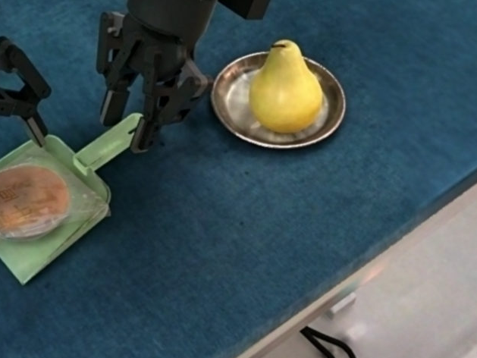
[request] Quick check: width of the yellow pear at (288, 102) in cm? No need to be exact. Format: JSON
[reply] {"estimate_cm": 7}
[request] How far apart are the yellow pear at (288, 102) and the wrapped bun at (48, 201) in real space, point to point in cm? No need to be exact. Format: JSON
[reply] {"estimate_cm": 24}
